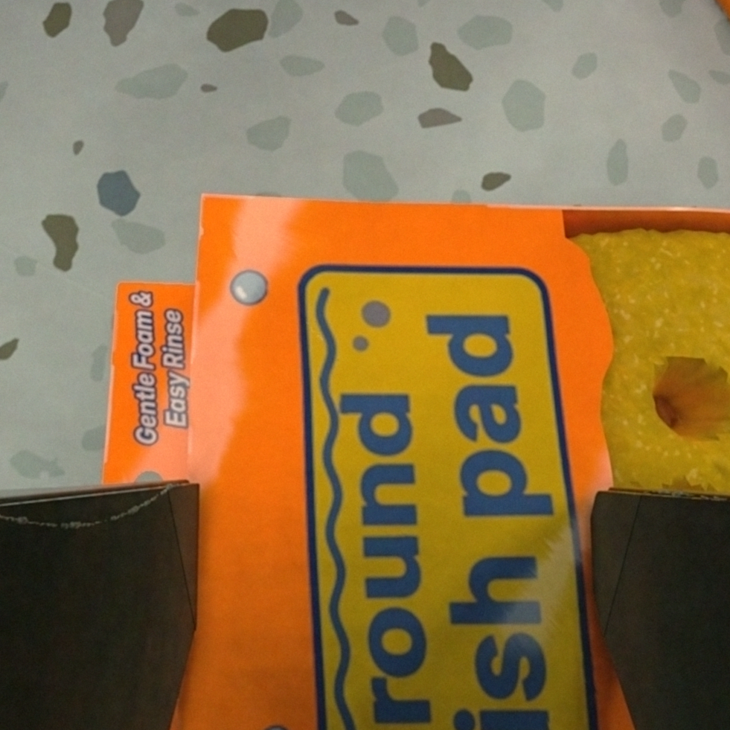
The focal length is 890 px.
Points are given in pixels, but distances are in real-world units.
distance between the spot at pixel (x=130, y=583) and the spot at pixel (x=3, y=276) ... 0.200 metres
the spot at pixel (x=647, y=225) z distance from camera ... 0.141 metres
the spot at pixel (x=647, y=225)–the spot at pixel (x=164, y=697) distance ... 0.098 metres
